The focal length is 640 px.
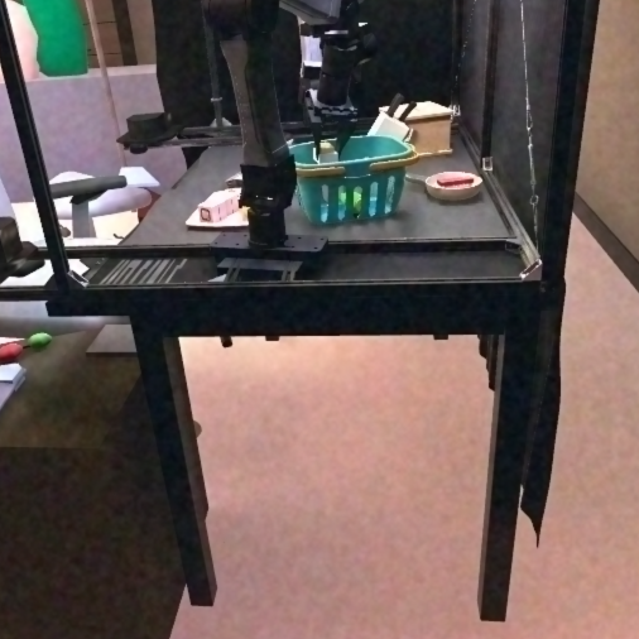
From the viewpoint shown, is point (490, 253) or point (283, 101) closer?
point (490, 253)

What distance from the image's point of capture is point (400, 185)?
4.096 ft

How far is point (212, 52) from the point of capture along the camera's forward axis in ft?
6.402

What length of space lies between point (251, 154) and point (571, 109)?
46.9cm

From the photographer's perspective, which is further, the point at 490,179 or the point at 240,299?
the point at 490,179

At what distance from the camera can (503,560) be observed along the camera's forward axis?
1.264 m

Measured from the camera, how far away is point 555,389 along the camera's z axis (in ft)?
3.396

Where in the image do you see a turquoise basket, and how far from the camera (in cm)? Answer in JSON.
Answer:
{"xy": [310, 173], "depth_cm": 116.9}

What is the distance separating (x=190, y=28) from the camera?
1.978 meters

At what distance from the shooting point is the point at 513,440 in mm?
1125

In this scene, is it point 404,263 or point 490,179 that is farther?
point 490,179

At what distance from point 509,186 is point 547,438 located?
1.622ft

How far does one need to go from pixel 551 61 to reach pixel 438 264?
0.345 m

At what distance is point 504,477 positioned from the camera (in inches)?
45.94

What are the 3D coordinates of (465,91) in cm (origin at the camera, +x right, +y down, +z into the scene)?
(42.0, -65.8, 186.5)

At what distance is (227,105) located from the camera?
6.754ft

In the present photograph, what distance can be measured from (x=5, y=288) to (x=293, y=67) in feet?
4.244

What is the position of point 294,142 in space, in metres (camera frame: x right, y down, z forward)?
(-0.072, -0.520, 1.872)
